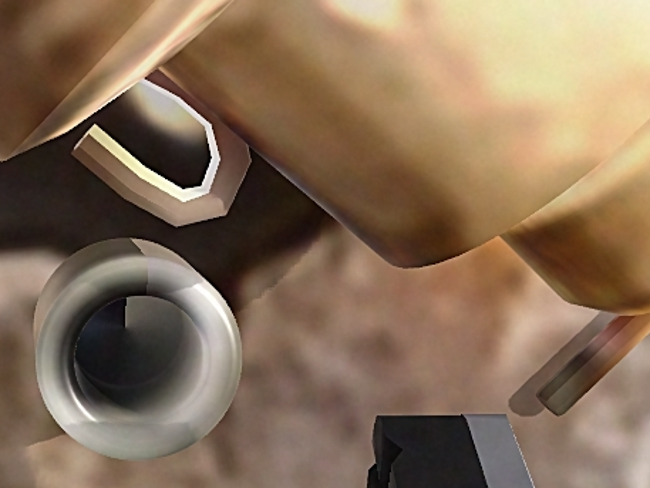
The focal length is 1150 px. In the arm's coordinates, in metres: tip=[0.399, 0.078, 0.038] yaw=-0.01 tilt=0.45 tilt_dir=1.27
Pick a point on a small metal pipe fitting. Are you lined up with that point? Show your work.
Small metal pipe fitting: pixel (97, 350)
Spot straight below the gripper: (104, 355)
Offset right in the image ~ -0.001 m
Offset up in the image ~ 0.001 m
Image right, in the arm's axes = (cos(yaw), sin(yaw)) = (cos(-0.01), sin(-0.01)) = (1.000, -0.010)
Image up, in the arm's axes = (-sin(yaw), cos(yaw)) = (0.010, 1.000)
Move = offset right * image right + offset up * image up = -0.001 * (1.000, -0.010) + 0.001 * (0.010, 1.000) = (-0.001, 0.001) m
New position = tip + move = (0.399, 0.078) + (-0.001, 0.001) = (0.398, 0.079) m
Distance to move = sqrt((-0.001)**2 + 0.001**2) = 0.001 m
Lined up (within 0.02 m)? 0.001 < 0.02, so yes
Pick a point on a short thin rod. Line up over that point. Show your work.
Short thin rod: pixel (600, 356)
Spot straight below the gripper: (104, 355)
Offset right in the image ~ 0.085 m
Offset up in the image ~ -0.002 m
Image right, in the arm's axes = (cos(yaw), sin(yaw)) = (cos(-0.01), sin(-0.01)) = (1.000, -0.010)
Image up, in the arm's axes = (-sin(yaw), cos(yaw)) = (0.010, 1.000)
Move = offset right * image right + offset up * image up = 0.085 * (1.000, -0.010) + (-0.002) * (0.010, 1.000) = (0.085, -0.003) m
New position = tip + move = (0.399, 0.078) + (0.085, -0.003) = (0.484, 0.075) m
Distance to move = sqrt(0.085**2 + (-0.003)**2) = 0.085 m
Lined up before moving (within 0.02 m)? 0.085 >= 0.02, so no
